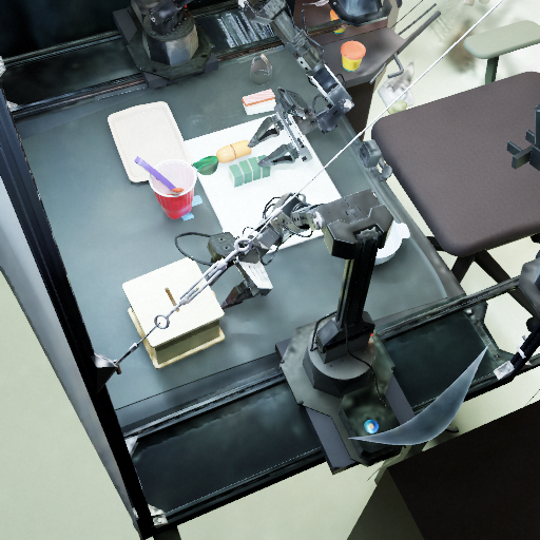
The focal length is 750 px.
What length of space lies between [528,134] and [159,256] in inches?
31.17

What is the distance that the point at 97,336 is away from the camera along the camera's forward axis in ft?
4.922

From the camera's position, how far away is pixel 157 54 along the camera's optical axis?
1.818 metres

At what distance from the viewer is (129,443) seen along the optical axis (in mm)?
1370

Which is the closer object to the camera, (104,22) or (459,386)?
(459,386)

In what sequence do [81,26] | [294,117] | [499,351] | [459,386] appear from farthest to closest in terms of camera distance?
[81,26], [294,117], [499,351], [459,386]

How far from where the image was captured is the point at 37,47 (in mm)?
1917

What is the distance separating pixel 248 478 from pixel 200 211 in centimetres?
61.0

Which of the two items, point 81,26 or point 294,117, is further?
point 81,26

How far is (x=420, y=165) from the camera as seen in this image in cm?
197.7

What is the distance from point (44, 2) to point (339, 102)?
30.19 inches

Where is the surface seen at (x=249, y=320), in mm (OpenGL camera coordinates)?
(-42, -102, -1531)

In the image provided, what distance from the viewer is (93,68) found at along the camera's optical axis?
74.45 inches

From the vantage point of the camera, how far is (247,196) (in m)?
1.687

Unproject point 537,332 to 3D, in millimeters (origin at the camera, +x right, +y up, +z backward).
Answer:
(475, -112, -1335)

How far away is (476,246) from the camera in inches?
73.42

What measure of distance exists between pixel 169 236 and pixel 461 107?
960 millimetres
